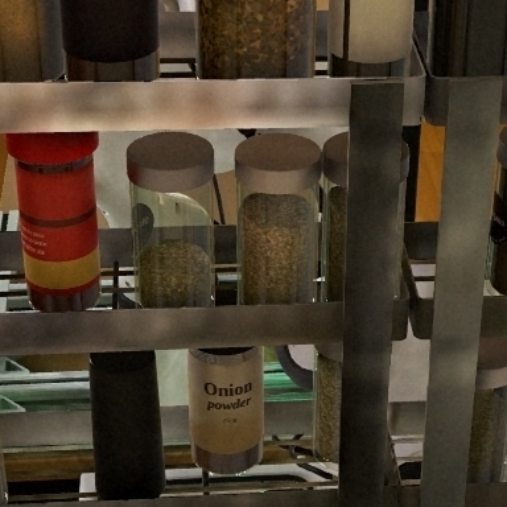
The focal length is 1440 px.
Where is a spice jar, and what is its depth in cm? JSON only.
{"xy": [176, 279], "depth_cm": 72.7}
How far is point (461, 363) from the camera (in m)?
0.757
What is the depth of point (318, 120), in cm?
67.8
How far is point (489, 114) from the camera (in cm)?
68.1
